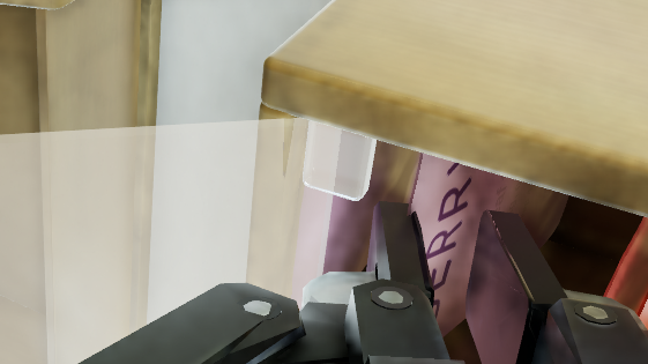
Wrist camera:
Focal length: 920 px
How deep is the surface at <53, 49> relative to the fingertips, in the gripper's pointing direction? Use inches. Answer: 2.5 in
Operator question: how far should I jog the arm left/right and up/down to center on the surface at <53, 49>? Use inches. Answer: Left: 3.4 in and up: 1.0 in
